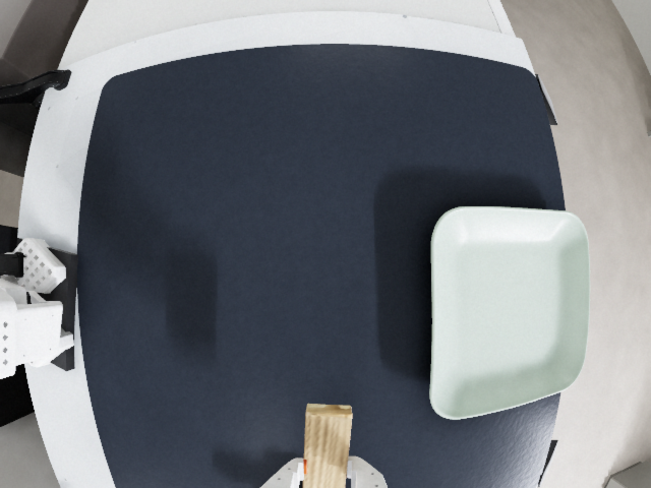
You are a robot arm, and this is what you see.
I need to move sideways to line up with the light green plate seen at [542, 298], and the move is 16cm to the right.
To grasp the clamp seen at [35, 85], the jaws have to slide left.
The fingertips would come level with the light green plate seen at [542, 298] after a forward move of 5cm.
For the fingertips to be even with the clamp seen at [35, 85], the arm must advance 4cm.
